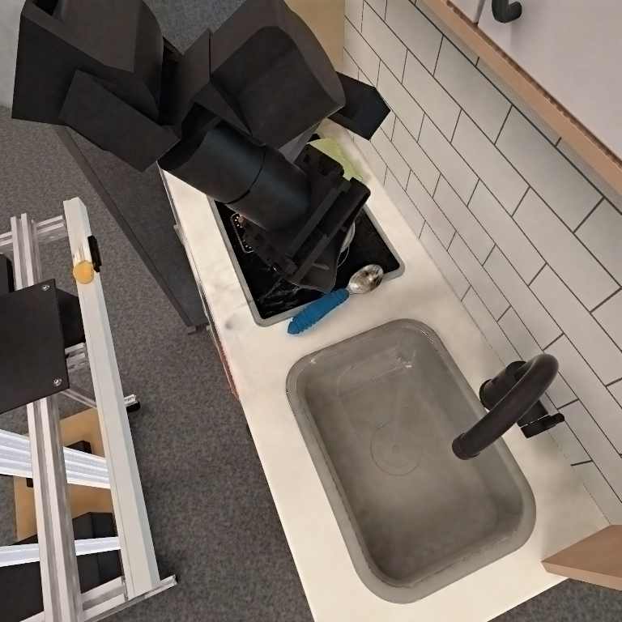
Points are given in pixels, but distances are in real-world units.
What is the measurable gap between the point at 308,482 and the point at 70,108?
34.2 cm

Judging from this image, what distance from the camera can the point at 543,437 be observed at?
0.398m

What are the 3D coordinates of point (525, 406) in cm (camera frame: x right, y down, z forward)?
(14.2, 6.3, 27.1)

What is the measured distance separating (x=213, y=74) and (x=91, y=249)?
341 millimetres

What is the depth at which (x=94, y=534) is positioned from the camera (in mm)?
818

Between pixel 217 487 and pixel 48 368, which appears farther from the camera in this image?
pixel 217 487

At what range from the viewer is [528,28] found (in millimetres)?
193

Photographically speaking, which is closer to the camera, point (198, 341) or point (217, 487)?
point (217, 487)

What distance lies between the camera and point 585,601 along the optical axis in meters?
0.887

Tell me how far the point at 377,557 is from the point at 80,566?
0.686m

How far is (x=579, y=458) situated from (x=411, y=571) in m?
0.190

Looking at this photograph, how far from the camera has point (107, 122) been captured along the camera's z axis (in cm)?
21.1

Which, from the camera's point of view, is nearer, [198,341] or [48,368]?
[48,368]

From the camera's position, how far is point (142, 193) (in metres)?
0.793

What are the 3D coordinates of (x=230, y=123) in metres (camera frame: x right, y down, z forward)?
(-0.048, -0.111, 0.241)

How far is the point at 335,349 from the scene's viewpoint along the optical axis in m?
0.442

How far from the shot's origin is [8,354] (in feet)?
1.377
